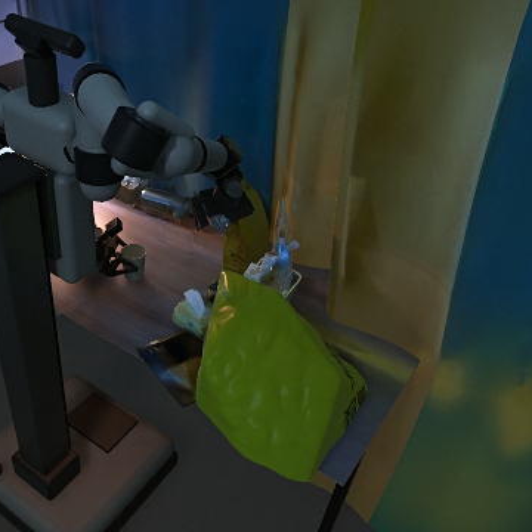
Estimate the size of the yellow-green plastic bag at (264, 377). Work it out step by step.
Real span ≈ 36.3 cm
Edges: (210, 322), (332, 446)
Span in pixels = sqrt((332 - 210)^2 + (446 - 322)^2) = 174 px
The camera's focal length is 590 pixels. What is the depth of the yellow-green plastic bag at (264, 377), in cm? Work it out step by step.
Distance from the camera = focal length * real span / span in pixels = 590 * 36.3 / 174 = 123.1 cm
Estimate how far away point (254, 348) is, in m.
1.217
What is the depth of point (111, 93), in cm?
91.2
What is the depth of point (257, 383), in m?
1.206
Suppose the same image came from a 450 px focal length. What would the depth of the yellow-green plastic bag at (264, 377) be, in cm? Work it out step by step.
Distance from the camera = focal length * real span / span in pixels = 450 * 36.3 / 174 = 93.9 cm
